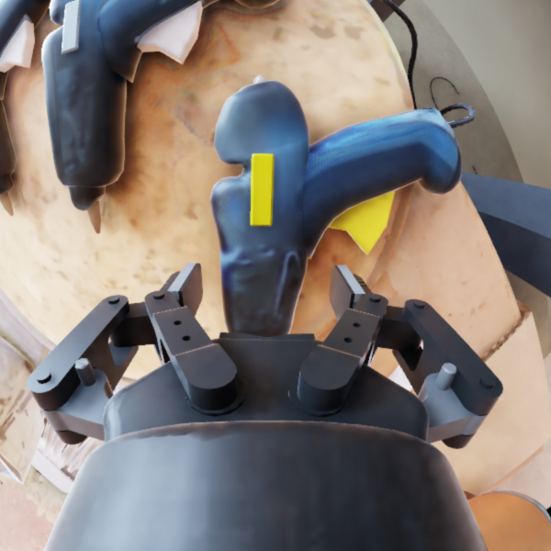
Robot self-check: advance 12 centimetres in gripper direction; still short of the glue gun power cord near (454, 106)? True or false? False
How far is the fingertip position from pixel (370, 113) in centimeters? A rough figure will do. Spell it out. Eleven centimetres
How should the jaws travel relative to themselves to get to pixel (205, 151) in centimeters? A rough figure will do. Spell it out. Left: three centimetres, up: seven centimetres, forward: two centimetres
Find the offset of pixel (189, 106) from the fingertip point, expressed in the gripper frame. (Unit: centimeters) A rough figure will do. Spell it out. Left: four centimetres, up: ten centimetres, forward: two centimetres
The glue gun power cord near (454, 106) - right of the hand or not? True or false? True
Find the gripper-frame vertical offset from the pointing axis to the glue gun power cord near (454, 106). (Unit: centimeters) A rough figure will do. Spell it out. Up: twelve centimetres
